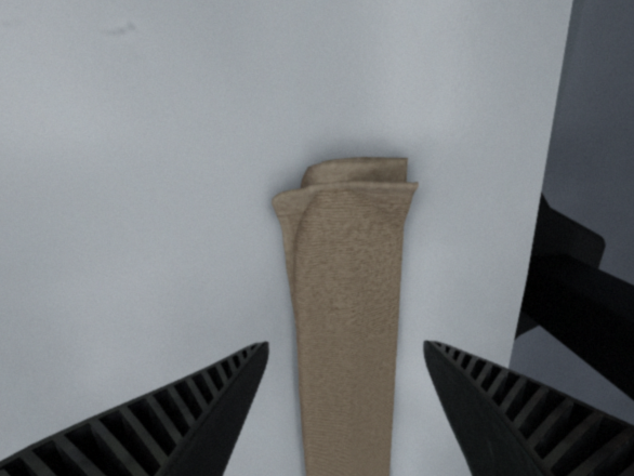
Using depth, how far is the long brown towel @ [349, 413] from the surface at [403, 385]? No need to be exact. Reply in plain English. -> Somewhere around 6 cm.
What is the distance between the camera and the surface at [382, 237]? No need to be exact. Reply in plain English. -> Maybe 19 cm.
how much further is the surface at [106, 347] than the surface at [83, 185] from the cam
No need to be exact. Reply in plain English. -> by 5 cm
Roughly how far is the surface at [106, 347] from the surface at [55, 357] in the actual scene? No need to be exact. Reply in plain English. -> 3 cm or so.
